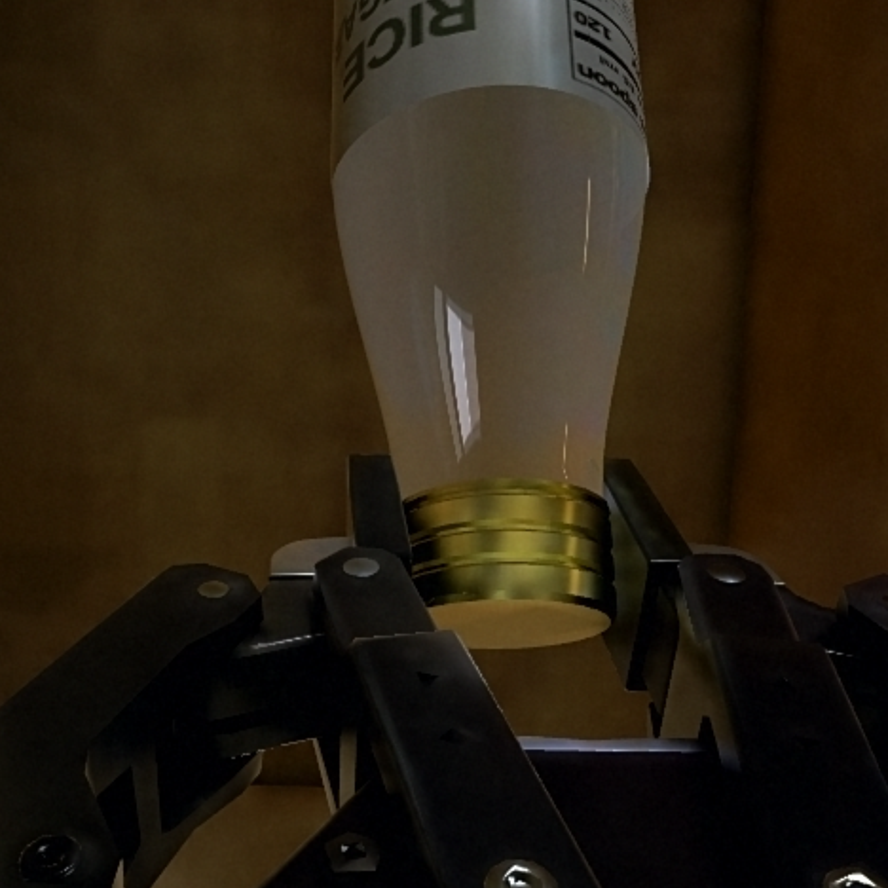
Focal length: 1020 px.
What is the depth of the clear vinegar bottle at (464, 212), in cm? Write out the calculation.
Actual span: about 5.0 cm
Endpoints: (334, 212), (642, 212)
Span in pixels = 642 - 334 = 308 px
Depth = focal length * actual span / span in pixels = 1020 * 5.0 / 308 = 16.6 cm
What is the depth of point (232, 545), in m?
0.267
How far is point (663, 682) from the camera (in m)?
0.134
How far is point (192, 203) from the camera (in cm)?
25.9
